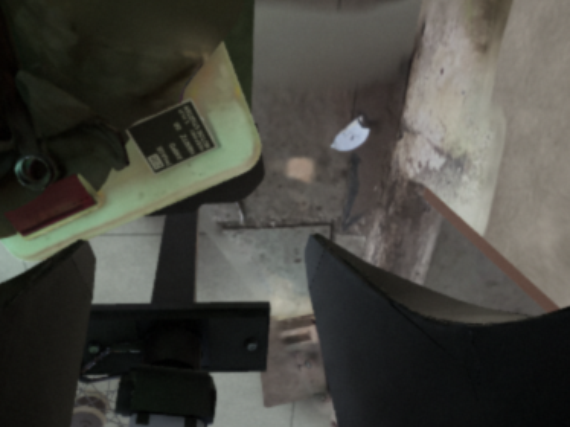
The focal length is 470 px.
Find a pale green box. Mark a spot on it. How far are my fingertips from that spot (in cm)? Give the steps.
Where the fingertips would meet: pixel (198, 231), depth ≈ 14.5 cm
Pale green box: pixel (201, 131), depth ≈ 31.6 cm
Ahead = object depth - fingertip depth = 31.6 - 14.5 = 17.1 cm
Right of the fingertips ≈ -0.8 cm
Down from the fingertips ≈ -8.6 cm
Total distance = √(ahead² + right² + down²) = √(17.1² + (-0.8)² + (-8.6)²) = 19.2 cm
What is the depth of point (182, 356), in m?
0.469
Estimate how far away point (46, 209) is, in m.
0.340
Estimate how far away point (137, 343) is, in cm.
51.0
